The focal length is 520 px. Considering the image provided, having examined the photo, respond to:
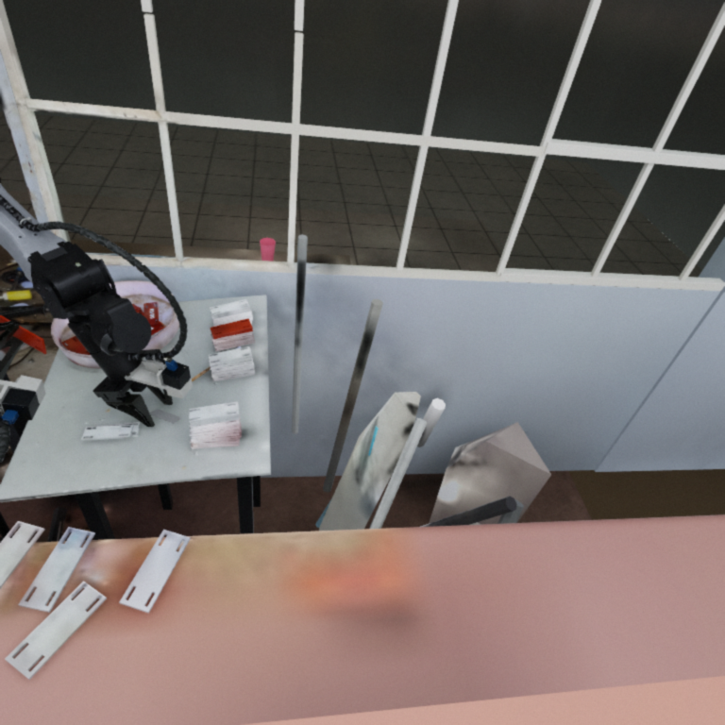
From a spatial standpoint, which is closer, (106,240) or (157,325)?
(106,240)

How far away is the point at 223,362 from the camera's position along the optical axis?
3.007 ft

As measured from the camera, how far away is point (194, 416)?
31.10 inches

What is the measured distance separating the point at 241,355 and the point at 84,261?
11.62 inches

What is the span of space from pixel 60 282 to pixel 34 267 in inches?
1.60

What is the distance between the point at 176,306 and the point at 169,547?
0.325m

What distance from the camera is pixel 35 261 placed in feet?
2.281

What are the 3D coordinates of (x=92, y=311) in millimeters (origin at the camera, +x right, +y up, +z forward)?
(-366, 69, 704)

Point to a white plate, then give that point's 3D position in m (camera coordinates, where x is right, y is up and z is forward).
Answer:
(45,639), at (-0.261, -0.228, 0.427)

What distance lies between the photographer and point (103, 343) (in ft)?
2.280

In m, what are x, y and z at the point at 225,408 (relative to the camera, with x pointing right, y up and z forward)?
(-0.213, -0.071, 0.803)

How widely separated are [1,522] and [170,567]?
1121 mm

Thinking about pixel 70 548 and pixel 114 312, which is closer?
pixel 70 548

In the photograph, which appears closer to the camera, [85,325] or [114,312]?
[114,312]

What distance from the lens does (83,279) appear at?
0.718 m

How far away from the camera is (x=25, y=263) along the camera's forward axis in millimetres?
705

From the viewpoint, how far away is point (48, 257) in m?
0.706

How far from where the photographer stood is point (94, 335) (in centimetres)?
71.7
